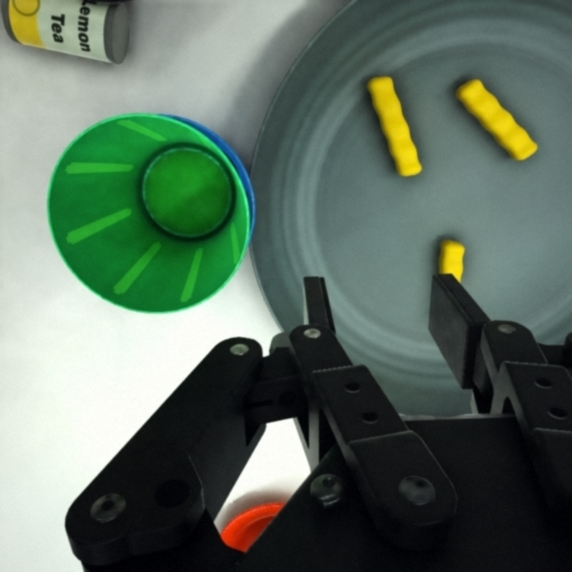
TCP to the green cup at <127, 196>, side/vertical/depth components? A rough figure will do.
left by 4 in; up by 1 in; forward by 4 in
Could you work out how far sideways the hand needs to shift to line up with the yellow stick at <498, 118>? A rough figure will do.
right by 3 in
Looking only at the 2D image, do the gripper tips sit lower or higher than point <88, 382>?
higher
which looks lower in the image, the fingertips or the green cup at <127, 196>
the fingertips
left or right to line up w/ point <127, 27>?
left
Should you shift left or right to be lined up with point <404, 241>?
right
